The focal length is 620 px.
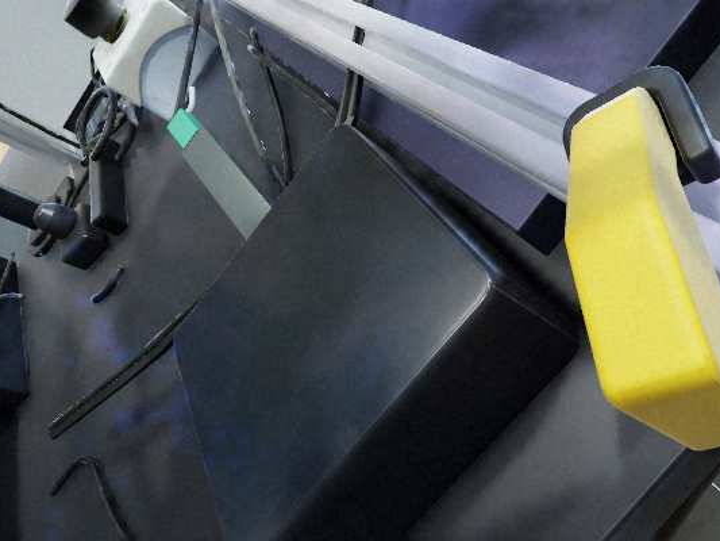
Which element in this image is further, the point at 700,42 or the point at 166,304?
the point at 166,304

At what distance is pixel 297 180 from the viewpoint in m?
0.24

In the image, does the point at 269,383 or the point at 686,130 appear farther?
the point at 269,383

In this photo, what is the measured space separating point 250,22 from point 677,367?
0.40 meters

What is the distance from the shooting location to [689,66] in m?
0.19

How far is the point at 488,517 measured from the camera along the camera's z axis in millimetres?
188

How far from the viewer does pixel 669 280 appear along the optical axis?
0.08m

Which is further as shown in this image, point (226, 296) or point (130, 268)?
point (130, 268)

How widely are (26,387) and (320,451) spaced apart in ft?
1.34

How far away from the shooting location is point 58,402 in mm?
451

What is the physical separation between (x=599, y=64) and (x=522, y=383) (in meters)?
0.10

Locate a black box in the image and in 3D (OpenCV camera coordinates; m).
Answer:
(314,367), at (-0.014, 0.030, 0.191)

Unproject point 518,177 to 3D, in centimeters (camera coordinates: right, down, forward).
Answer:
(5.2, -3.1, 20.3)

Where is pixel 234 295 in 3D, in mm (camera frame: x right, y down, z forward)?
(-48, 10, 239)

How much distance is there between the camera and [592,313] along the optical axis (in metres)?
0.09

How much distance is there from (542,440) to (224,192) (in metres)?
0.18

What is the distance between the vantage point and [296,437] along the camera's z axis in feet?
0.60

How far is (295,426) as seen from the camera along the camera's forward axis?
0.612 ft
